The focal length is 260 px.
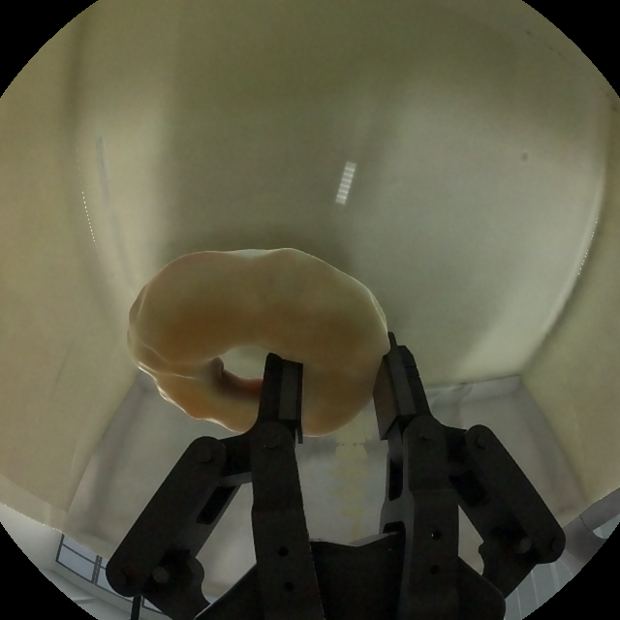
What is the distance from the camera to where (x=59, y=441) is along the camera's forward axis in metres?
0.081

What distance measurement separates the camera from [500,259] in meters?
0.118

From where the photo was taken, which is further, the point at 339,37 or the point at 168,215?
the point at 168,215

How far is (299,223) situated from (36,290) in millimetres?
137

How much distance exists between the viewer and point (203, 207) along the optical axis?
0.106 m

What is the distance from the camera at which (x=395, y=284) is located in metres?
0.130

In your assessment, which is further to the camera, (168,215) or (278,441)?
(168,215)

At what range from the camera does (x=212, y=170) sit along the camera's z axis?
3.80 inches

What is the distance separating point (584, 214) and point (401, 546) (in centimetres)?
20.8

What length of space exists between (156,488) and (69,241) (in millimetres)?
154

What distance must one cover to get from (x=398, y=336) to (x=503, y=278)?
0.251 ft

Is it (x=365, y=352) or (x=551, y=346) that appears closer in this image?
(x=365, y=352)

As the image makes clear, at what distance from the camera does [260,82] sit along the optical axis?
7.4 centimetres

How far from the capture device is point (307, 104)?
3.18 inches

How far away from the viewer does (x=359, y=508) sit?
0.120 metres

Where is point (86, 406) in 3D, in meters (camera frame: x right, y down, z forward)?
(-0.137, 0.059, 0.109)

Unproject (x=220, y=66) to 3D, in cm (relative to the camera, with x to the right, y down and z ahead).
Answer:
(-3.7, -10.0, 6.8)

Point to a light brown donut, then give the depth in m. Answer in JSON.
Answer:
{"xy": [289, 297], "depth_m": 0.068}
